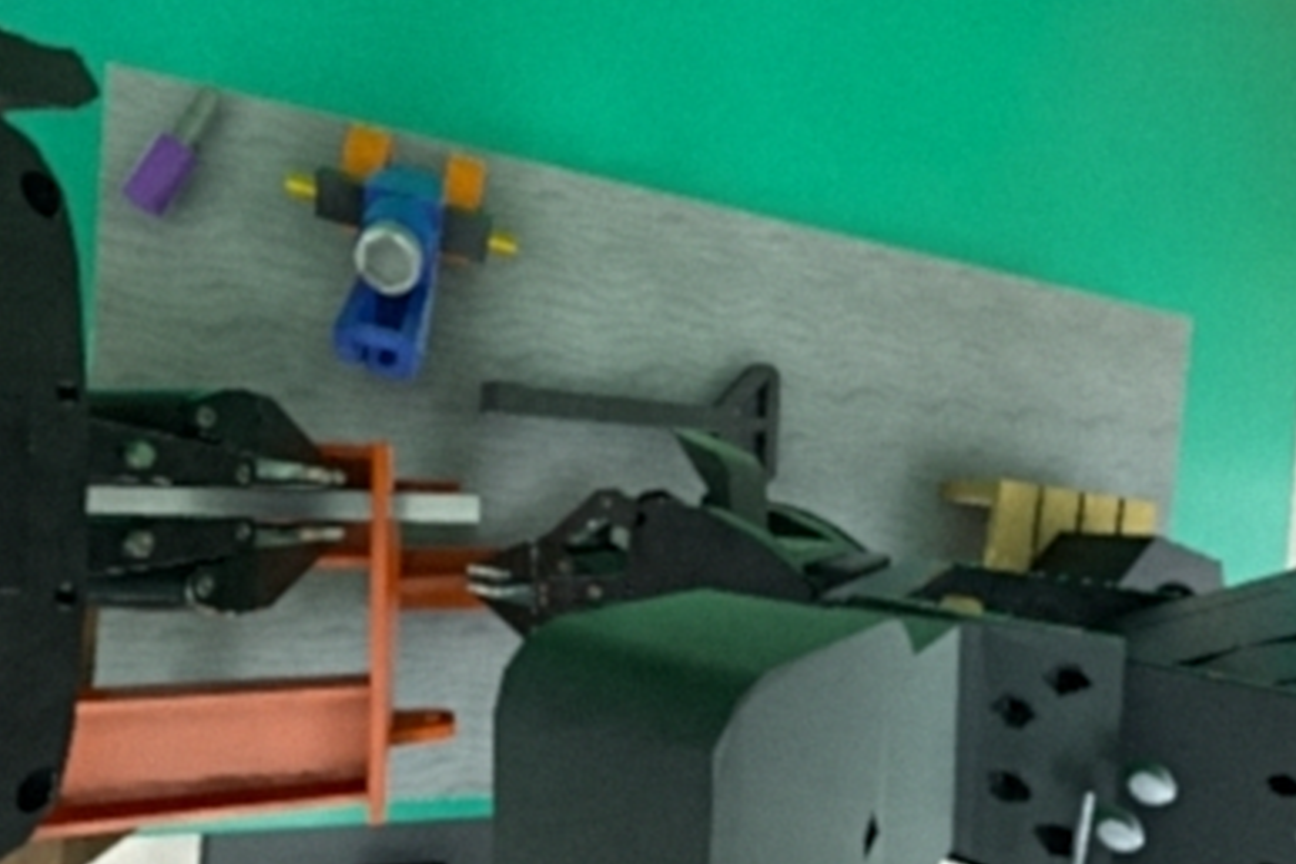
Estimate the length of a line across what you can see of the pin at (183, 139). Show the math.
True size ≈ 5.9 cm
Edges: (138, 206), (217, 89)
Size in the image = √((217 - 138)² + (206 - 89)²) = 141 px
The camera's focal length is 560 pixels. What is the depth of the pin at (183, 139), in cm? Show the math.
Distance = focal length × true size / size in the image = 560 × 5.9 / 141 = 23.4 cm
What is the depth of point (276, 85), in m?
0.314
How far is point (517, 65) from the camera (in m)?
0.346
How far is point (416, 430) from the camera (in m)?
0.262
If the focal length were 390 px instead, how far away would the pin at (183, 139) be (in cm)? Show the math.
Distance = focal length × true size / size in the image = 390 × 5.9 / 141 = 16.3 cm
